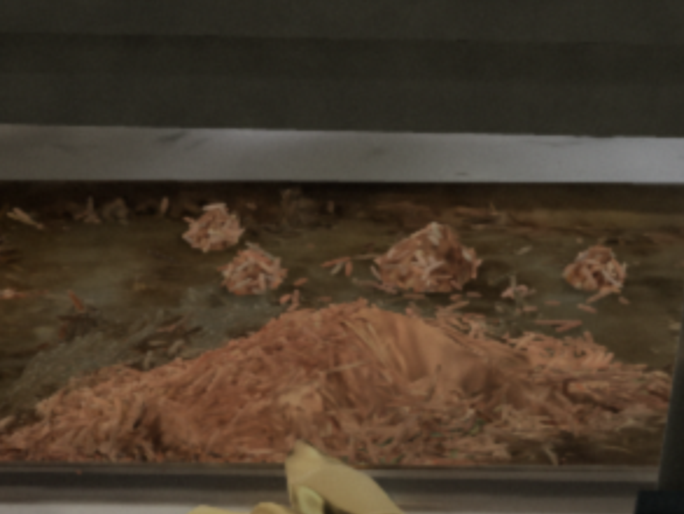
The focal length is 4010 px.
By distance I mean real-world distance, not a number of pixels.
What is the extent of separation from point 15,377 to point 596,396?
32.6 centimetres

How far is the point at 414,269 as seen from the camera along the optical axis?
2.354 metres

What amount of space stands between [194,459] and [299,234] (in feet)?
1.255

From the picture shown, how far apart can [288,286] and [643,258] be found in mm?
215

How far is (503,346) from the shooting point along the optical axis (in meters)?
2.245

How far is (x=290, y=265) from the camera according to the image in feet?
7.884

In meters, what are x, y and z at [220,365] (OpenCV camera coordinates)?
(-0.066, 0.059, 2.185)

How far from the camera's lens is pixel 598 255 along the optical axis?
2.354 meters

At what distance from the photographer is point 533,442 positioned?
2136 millimetres

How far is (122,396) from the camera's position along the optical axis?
7.138 ft

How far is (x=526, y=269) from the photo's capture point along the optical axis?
7.828ft

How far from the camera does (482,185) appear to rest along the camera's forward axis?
2.479 metres

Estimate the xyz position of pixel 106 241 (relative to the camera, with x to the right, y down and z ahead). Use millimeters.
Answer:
(-144, -9, 2449)

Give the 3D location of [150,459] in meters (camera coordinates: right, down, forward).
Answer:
(-0.101, 0.107, 2.130)

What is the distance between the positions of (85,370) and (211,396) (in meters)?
0.116

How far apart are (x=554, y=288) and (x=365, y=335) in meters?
0.191

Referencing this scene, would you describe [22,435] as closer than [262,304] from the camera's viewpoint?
Yes

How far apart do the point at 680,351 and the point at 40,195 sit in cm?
75.4

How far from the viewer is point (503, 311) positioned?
90.92 inches
